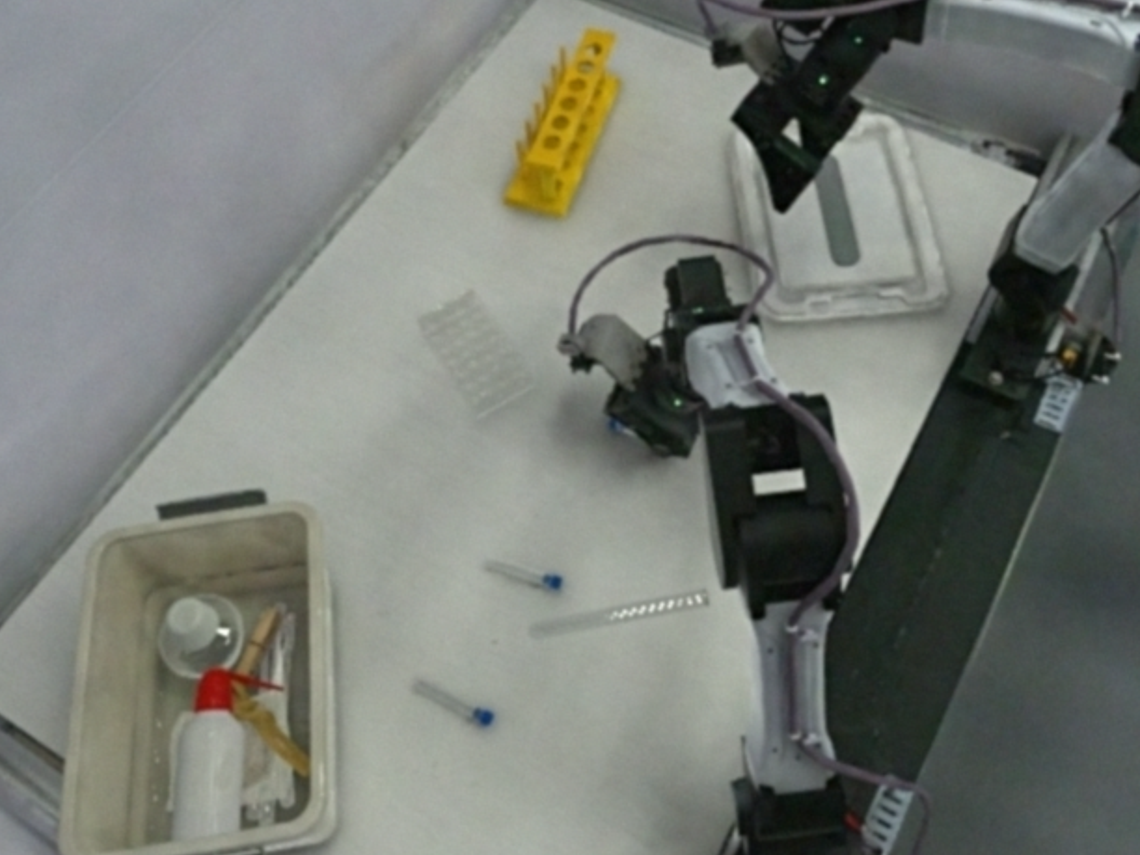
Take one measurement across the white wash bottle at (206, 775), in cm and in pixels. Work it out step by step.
Real size ≈ 5.7 cm
Opposite edges: (175, 774), (242, 778)
Apparent size = √((242 − 175)² + (778 − 774)²) = 67 px
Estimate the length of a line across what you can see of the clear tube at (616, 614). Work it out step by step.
Real size ≈ 17.8 cm
Opposite edges: (527, 632), (707, 596)
Apparent size = √((707 − 527)² + (632 − 596)²) = 184 px
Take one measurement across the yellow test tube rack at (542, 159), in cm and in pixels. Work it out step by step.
Real size ≈ 24.8 cm
Opposite edges: (527, 210), (602, 32)
Apparent size = √((602 − 527)² + (210 − 32)²) = 193 px
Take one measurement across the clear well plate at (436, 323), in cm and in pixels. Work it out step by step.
Real size ≈ 13.8 cm
Opposite edges: (443, 302), (508, 400)
Apparent size = √((508 − 443)² + (400 − 302)²) = 118 px
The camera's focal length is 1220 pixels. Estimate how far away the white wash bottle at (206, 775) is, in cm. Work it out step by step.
Distance from the camera = focal length × real size ÷ apparent size = 1220 × 5.7 ÷ 67 = 103.8 cm
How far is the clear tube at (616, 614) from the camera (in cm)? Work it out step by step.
Distance from the camera = focal length × real size ÷ apparent size = 1220 × 17.8 ÷ 184 = 118.0 cm
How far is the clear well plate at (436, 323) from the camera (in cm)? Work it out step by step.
Distance from the camera = focal length × real size ÷ apparent size = 1220 × 13.8 ÷ 118 = 142.7 cm
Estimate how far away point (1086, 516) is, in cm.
122.7
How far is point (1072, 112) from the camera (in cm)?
149.5
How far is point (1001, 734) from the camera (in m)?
1.11
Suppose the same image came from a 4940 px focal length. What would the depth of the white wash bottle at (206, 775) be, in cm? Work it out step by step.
Distance from the camera = focal length × real size ÷ apparent size = 4940 × 5.7 ÷ 67 = 420.3 cm
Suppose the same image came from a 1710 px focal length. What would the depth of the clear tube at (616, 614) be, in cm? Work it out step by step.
Distance from the camera = focal length × real size ÷ apparent size = 1710 × 17.8 ÷ 184 = 165.4 cm
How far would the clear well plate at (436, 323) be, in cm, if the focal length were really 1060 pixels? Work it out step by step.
Distance from the camera = focal length × real size ÷ apparent size = 1060 × 13.8 ÷ 118 = 124.0 cm
